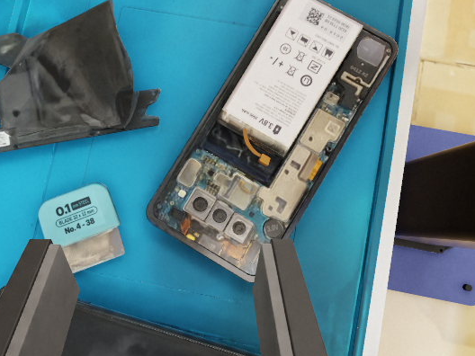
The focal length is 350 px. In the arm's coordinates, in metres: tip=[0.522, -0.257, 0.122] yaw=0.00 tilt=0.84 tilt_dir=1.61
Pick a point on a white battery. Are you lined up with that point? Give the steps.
White battery: pixel (282, 66)
Going straight down, the gripper lands at: (181, 250)
Offset right in the picture ~ 0.052 m
Offset up in the picture ~ 0.096 m
Picture right, in the arm's axes = (cos(yaw), sin(yaw)) = (cos(0.00), sin(0.00)) = (1.000, 0.000)
Picture up, in the arm's axes = (-sin(yaw), cos(yaw)) = (0.000, 1.000)
Move = offset right * picture right + offset up * picture up = 0.052 * (1.000, 0.000) + 0.096 * (0.000, 1.000) = (0.052, 0.096) m
Goal = tip + move = (0.522, -0.257) + (0.052, 0.096) = (0.574, -0.161) m
Distance to move = sqrt(0.052**2 + 0.096**2) = 0.109 m
Lined up (within 0.02 m)? 0.109 >= 0.02, so no
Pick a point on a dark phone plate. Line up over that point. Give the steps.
Dark phone plate: pixel (34, 101)
Going straight down, the gripper lands at: (181, 250)
Offset right in the picture ~ -0.080 m
Offset up in the picture ~ 0.080 m
Picture right, in the arm's axes = (cos(yaw), sin(yaw)) = (cos(0.00), sin(0.00)) = (1.000, 0.000)
Picture up, in the arm's axes = (-sin(yaw), cos(yaw)) = (0.000, 1.000)
Move = offset right * picture right + offset up * picture up = -0.080 * (1.000, 0.000) + 0.080 * (0.000, 1.000) = (-0.080, 0.080) m
Goal = tip + move = (0.522, -0.257) + (-0.080, 0.080) = (0.442, -0.177) m
Distance to move = sqrt((-0.080)**2 + 0.080**2) = 0.113 m
Lined up already (within 0.02 m)? 0.113 >= 0.02, so no
